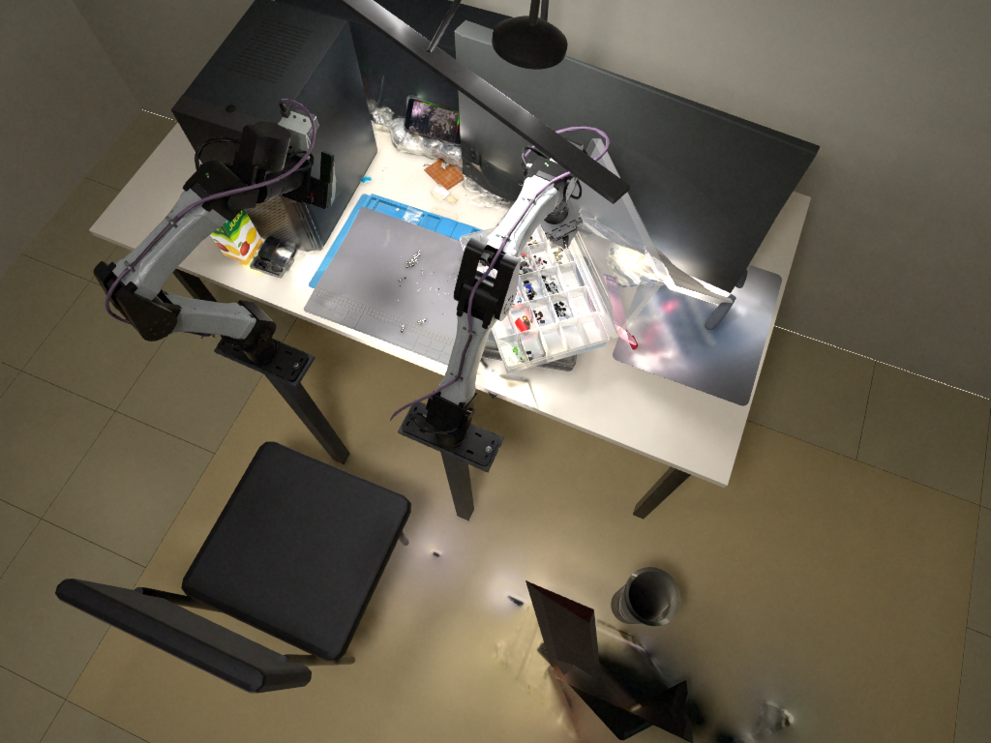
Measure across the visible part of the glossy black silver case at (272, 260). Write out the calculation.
Real size ≈ 8.9 cm
Opposite edges: (268, 274), (280, 239)
Size in pixels = √((280 − 268)² + (274 − 239)²) = 37 px
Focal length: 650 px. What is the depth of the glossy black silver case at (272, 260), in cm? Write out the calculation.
Depth = focal length × real size / size in pixels = 650 × 8.9 / 37 = 156.4 cm
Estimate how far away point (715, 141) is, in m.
1.206
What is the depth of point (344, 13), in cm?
152.6
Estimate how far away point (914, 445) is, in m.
2.209
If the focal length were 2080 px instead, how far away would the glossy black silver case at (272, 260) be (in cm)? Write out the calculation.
Depth = focal length × real size / size in pixels = 2080 × 8.9 / 37 = 500.3 cm
